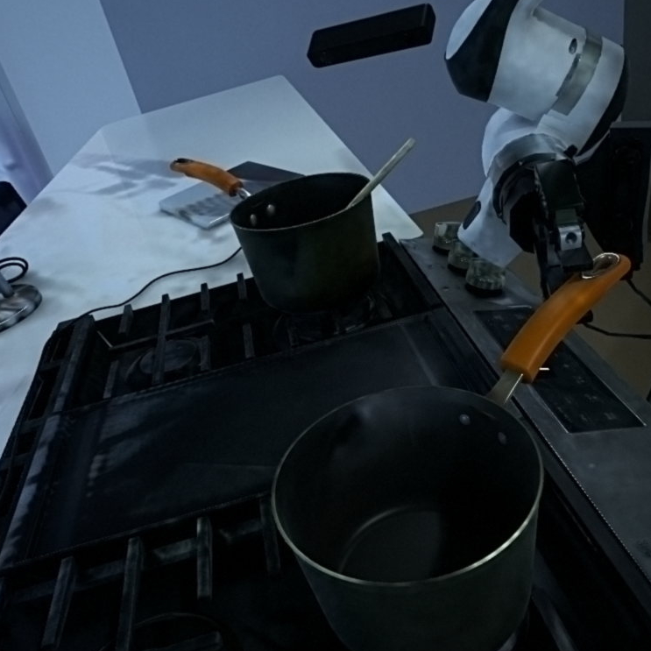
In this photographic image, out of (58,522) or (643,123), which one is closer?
(643,123)

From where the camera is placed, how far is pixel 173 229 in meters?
1.322

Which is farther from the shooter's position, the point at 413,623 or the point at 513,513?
the point at 513,513

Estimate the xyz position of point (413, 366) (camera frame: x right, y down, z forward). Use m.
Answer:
(0.096, 0.045, 0.688)

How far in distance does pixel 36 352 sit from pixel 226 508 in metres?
0.559

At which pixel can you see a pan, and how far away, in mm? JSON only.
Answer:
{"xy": [371, 537], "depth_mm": 495}

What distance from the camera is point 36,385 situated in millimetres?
850

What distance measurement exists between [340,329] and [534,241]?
0.887 feet

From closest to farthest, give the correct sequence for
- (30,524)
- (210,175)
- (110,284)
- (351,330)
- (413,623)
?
1. (413,623)
2. (30,524)
3. (351,330)
4. (210,175)
5. (110,284)

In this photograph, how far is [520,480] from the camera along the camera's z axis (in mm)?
423

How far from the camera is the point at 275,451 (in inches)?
24.32

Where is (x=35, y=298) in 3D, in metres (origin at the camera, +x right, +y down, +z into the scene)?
(-0.516, -0.048, 1.129)

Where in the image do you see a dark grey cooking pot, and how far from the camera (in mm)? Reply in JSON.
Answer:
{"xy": [323, 265], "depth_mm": 767}

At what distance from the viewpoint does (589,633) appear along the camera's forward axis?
447 mm

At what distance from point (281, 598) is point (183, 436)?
8.45 inches

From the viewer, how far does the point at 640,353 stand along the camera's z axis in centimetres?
205.5

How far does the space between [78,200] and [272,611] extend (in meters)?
1.435

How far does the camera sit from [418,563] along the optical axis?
18.30 inches

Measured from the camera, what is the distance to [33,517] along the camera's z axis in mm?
609
